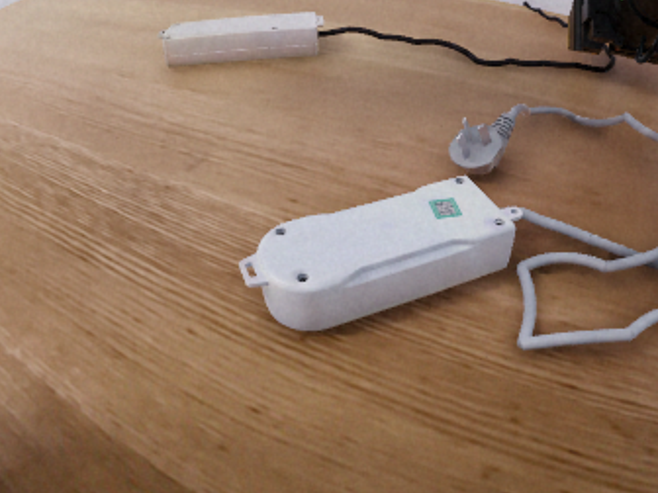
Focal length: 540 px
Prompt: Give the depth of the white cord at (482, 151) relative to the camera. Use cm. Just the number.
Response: 33.7

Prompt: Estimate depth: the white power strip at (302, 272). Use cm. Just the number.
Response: 24.8

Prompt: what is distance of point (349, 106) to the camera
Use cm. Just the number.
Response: 43.4

